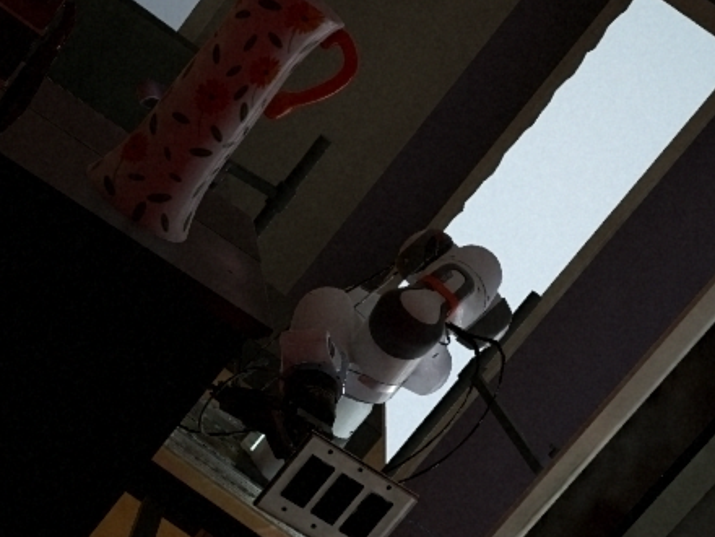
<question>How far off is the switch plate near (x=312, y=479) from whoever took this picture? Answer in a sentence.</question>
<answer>The z-distance from the camera to the switch plate near (x=312, y=479) is 6.1 ft.</answer>
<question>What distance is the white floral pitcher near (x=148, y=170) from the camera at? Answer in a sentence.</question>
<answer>In camera coordinates, the white floral pitcher near (x=148, y=170) has a depth of 5.9 ft.</answer>
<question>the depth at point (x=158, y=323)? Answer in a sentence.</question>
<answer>Point (x=158, y=323) lies at roughly 5.9 ft from the camera.</answer>
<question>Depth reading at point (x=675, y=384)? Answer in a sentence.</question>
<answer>The distance between the camera and point (x=675, y=384) comes out to 6.0 ft.</answer>
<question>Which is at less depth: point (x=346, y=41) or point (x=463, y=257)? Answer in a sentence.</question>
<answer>Of point (x=346, y=41) and point (x=463, y=257), the one in front from the camera's view is point (x=346, y=41).</answer>
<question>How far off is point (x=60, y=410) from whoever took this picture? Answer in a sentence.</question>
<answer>Point (x=60, y=410) is at a depth of 6.0 ft.</answer>
